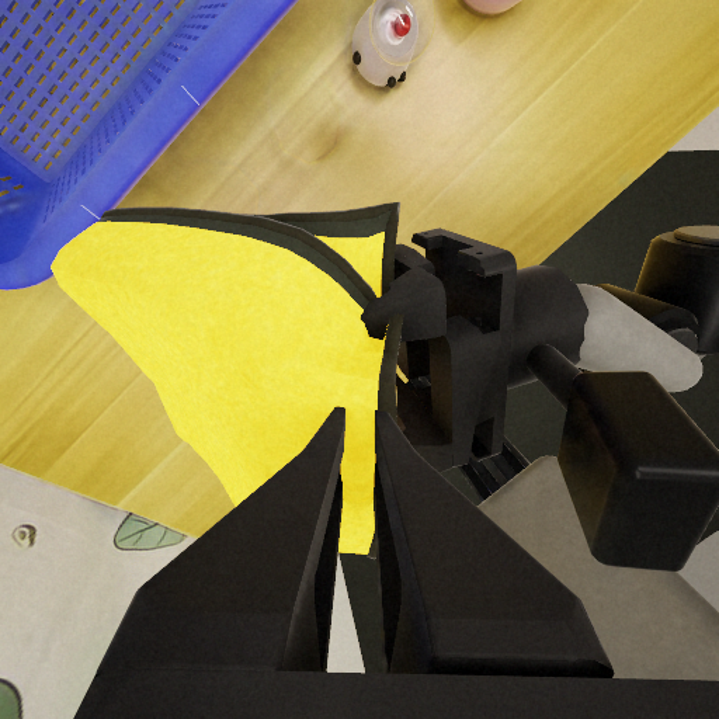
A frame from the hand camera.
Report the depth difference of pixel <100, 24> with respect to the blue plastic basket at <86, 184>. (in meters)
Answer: Around 0.041 m, I think.
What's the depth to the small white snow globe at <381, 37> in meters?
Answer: 0.231 m.
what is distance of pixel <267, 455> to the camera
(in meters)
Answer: That's 0.122 m.
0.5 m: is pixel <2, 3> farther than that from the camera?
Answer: no
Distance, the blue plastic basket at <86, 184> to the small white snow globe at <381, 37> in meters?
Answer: They're about 0.199 m apart.
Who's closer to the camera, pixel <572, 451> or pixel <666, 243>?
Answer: I'd say pixel <572, 451>.
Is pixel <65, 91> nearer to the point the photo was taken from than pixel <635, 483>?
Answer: no
